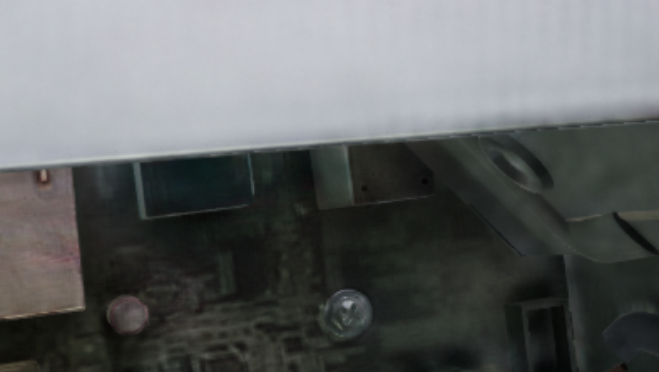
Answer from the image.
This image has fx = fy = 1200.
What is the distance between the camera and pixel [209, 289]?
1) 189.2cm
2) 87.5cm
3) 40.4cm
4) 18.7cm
4
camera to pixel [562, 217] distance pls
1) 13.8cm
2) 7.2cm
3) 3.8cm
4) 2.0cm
1
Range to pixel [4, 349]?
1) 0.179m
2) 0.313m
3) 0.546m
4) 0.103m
1
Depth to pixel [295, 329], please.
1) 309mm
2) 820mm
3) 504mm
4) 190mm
4
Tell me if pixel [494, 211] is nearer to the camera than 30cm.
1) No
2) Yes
2
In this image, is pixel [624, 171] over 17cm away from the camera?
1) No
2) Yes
1
